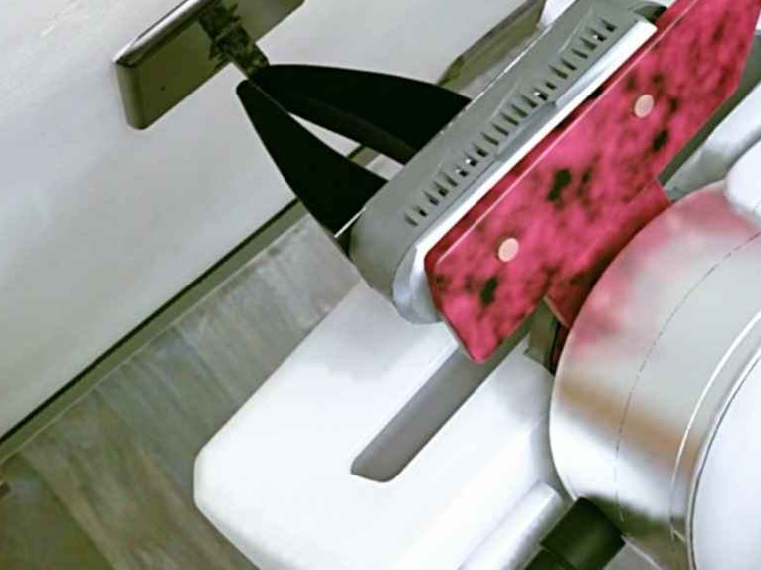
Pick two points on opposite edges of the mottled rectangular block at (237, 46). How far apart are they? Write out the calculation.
Physical size ≈ 1.4 cm
Edge pixels: (226, 33), (257, 70)
Apparent size = √((257 - 226)² + (70 - 33)²) = 48 px
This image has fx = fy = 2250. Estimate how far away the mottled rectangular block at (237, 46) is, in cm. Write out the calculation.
Distance from the camera = focal length · physical size / apparent size = 2250 · 1.4 / 48 = 65.6 cm
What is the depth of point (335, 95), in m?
0.61
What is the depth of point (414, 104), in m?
0.59
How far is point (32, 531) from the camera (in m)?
1.51
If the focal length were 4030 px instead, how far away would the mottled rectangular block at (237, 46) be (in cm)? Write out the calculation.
Distance from the camera = focal length · physical size / apparent size = 4030 · 1.4 / 48 = 117.5 cm
